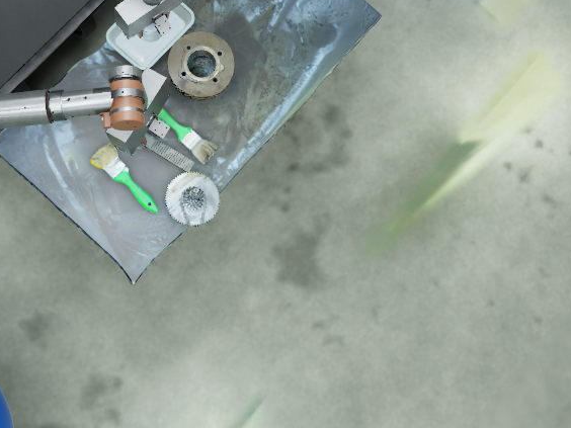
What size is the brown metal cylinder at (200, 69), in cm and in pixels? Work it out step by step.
Physical size ≈ 13.8 cm
Endpoints: (200, 31), (200, 101)
Size in the image = 101 - 31 = 70 px
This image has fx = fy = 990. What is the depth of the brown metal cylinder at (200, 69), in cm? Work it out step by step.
Depth = focal length * physical size / size in the image = 990 * 13.8 / 70 = 195.2 cm
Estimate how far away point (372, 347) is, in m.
2.672
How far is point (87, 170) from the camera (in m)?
1.981
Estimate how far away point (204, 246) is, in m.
2.680
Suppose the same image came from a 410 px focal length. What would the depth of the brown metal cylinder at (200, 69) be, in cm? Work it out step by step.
Depth = focal length * physical size / size in the image = 410 * 13.8 / 70 = 80.8 cm
